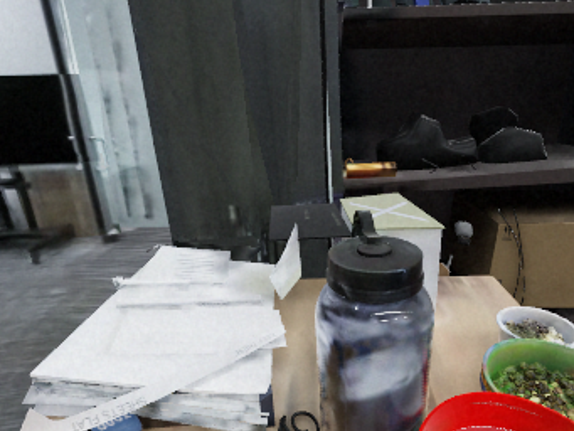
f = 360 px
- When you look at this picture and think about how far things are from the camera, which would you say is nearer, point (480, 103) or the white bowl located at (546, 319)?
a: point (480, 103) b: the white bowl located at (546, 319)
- b
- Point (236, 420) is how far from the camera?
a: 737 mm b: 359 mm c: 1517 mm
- b
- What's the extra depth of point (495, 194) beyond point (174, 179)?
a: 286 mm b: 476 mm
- a
